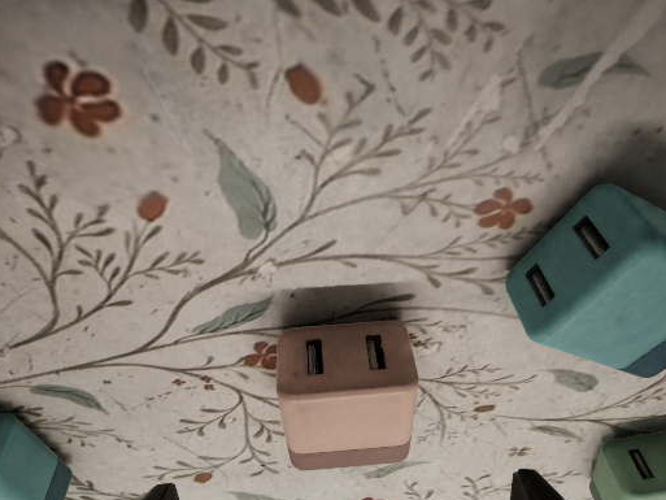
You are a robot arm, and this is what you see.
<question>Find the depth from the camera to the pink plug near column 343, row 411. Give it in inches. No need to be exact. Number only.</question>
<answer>6</answer>
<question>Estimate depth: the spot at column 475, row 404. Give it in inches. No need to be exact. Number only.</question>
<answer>8</answer>
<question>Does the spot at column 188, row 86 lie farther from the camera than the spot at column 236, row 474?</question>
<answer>nope</answer>
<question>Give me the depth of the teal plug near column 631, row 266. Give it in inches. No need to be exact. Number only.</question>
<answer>4</answer>
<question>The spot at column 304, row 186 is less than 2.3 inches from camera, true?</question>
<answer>nope</answer>
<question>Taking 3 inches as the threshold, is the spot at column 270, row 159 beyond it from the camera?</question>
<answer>yep</answer>
